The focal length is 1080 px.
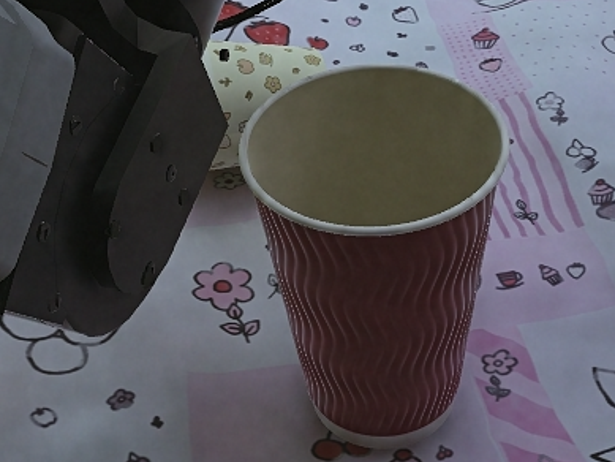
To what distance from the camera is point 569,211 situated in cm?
51.8

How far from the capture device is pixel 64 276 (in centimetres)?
22.1

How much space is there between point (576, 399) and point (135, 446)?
0.580 ft

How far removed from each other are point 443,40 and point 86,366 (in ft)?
0.997

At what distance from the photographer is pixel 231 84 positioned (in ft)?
1.635

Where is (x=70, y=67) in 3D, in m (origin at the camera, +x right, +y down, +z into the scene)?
(-0.046, -0.032, 0.208)

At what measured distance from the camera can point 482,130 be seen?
0.369 meters

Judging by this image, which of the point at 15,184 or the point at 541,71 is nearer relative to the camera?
the point at 15,184

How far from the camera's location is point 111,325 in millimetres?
245

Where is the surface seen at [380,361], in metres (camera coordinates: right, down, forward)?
(0.025, 0.046, 0.376)

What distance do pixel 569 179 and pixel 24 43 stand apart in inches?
15.02

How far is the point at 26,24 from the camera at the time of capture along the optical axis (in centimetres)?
19.4

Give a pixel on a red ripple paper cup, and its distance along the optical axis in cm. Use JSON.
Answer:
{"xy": [367, 138], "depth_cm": 40.2}

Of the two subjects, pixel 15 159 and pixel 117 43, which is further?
pixel 117 43

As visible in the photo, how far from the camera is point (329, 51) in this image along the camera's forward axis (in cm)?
62.3

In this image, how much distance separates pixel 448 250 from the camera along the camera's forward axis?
1.118 feet

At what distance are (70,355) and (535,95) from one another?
28.4 cm

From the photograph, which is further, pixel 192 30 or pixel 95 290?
pixel 192 30
